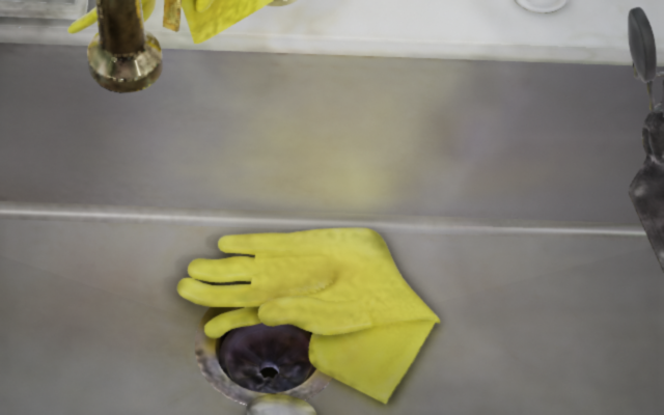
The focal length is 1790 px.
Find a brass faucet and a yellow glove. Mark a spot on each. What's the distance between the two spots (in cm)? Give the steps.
Brass faucet: pixel (126, 42), depth ≈ 117.0 cm
Yellow glove: pixel (304, 293), depth ≈ 149.4 cm
Offset across the image ≈ 21.1 cm
Depth offset = 149.4 - 117.0 = 32.4 cm
Total distance = sqrt(offset across the image^2 + depth offset^2) = sqrt(21.1^2 + 32.4^2) = 38.7 cm
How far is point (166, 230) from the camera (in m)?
1.534
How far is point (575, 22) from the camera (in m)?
1.385
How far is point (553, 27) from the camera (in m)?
1.381
